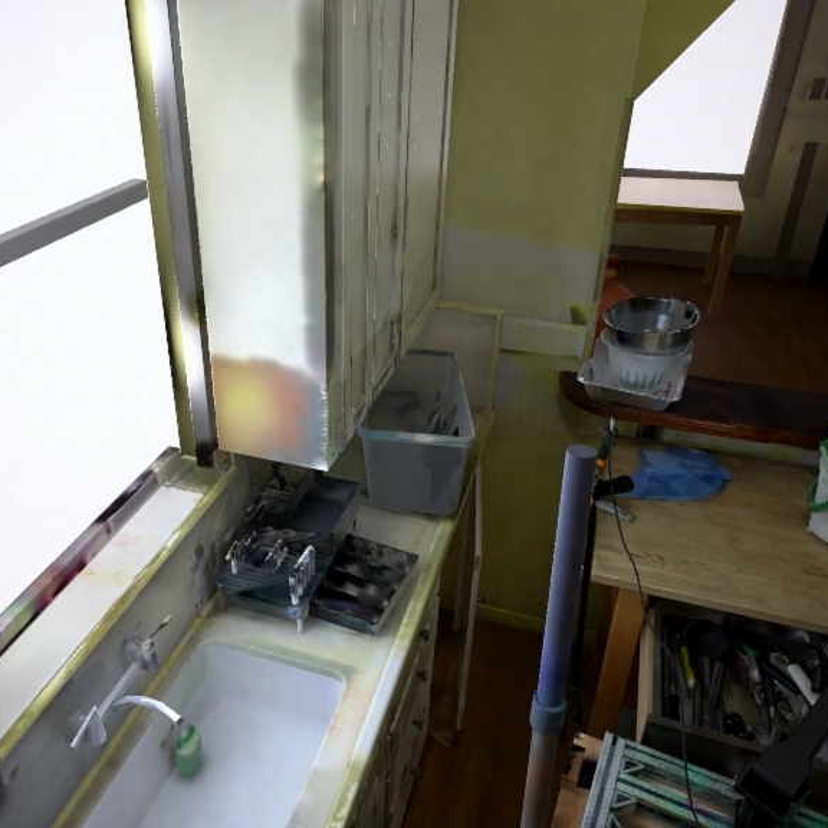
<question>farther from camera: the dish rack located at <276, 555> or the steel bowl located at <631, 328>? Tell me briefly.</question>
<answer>My answer is the steel bowl.</answer>
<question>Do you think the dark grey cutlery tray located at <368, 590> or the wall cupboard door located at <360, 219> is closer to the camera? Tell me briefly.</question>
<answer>That's the wall cupboard door.</answer>
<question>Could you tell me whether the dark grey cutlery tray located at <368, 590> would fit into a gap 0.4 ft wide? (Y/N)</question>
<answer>N</answer>
